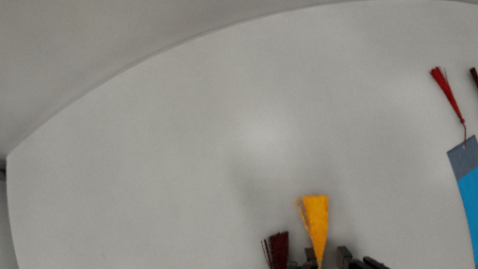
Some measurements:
the bookmark @ (x=474, y=176) left/right of gripper:
Right
distance, fingertips to the red bookmark @ (x=278, y=248):
4.8 centimeters
the spot at pixel (x=441, y=122) lateral displacement from the jaws:
17.1 centimeters to the right
side offset from the gripper to the spot at pixel (x=283, y=120):
3.5 centimeters to the left
measured depth of the bookmark @ (x=474, y=176):
21.1 centimeters
the spot at pixel (x=322, y=101) forward offset from the fingertips along the tool axis:
6.3 centimeters
